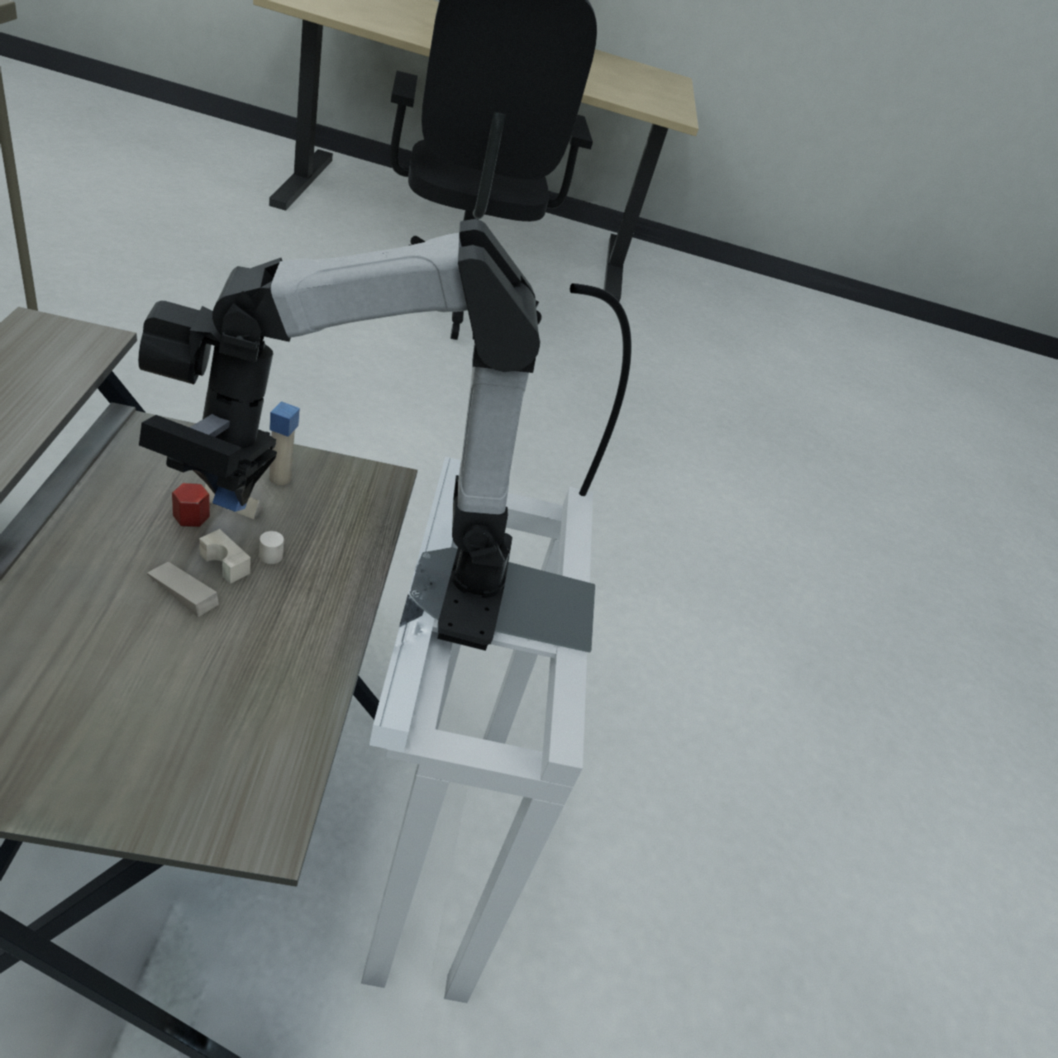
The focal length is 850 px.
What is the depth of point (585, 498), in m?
1.33
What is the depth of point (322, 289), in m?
0.80
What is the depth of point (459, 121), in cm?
257.8
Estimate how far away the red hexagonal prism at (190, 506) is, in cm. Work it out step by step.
Physical span ≈ 5.4 cm
Edges: (190, 483), (190, 526)
Span in the image = 526 - 483 = 43 px
Depth = focal length × physical span / span in the image = 850 × 5.4 / 43 = 106.7 cm
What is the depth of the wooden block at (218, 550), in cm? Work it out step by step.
Physical span ≈ 6.9 cm
Edges: (204, 536), (245, 576)
Span in the image = √((245 - 204)² + (576 - 536)²) = 57 px
Depth = focal length × physical span / span in the image = 850 × 6.9 / 57 = 102.9 cm
